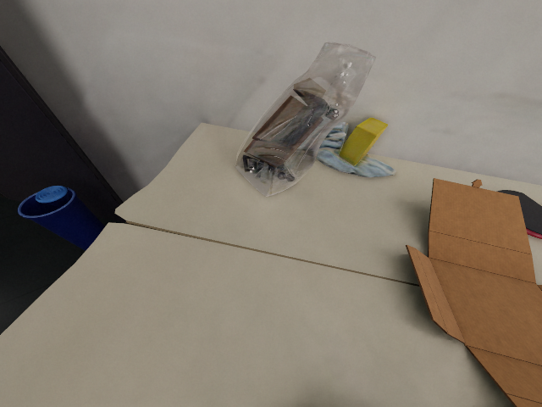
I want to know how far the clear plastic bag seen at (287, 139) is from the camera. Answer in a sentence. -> In this image, the depth of the clear plastic bag seen at (287, 139) is roughly 31.3 centimetres.
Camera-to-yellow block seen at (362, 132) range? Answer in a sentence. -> Looking through the camera, the yellow block seen at (362, 132) is about 43.7 centimetres away.
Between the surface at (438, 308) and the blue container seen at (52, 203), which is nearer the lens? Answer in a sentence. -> Between the blue container seen at (52, 203) and the surface at (438, 308), the lens is nearest to the surface at (438, 308).
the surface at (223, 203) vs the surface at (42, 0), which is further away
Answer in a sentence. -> Of the surface at (223, 203) and the surface at (42, 0), the more distant from the viewpoint is the surface at (42, 0).
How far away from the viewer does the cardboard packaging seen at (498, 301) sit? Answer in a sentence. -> The z-distance from the camera to the cardboard packaging seen at (498, 301) is 28.3 centimetres.
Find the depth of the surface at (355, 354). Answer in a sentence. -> Relative to the camera, the surface at (355, 354) sits at a depth of 22.0 centimetres.
